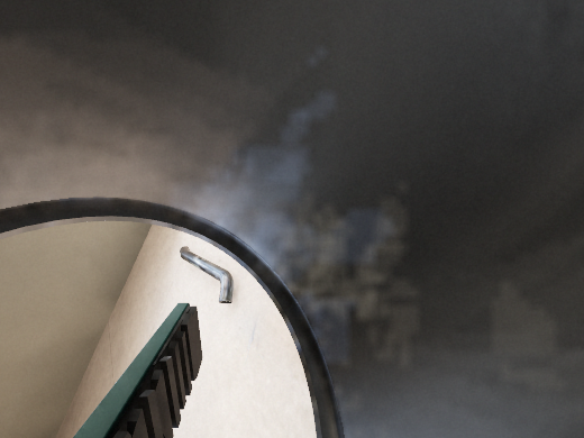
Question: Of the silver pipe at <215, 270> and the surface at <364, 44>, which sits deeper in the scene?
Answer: I'd go with the silver pipe at <215, 270>.

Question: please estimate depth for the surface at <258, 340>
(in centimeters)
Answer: Somewhere near 137.7 centimetres.

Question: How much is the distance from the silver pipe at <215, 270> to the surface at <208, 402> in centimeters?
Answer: roughly 82.3 centimetres

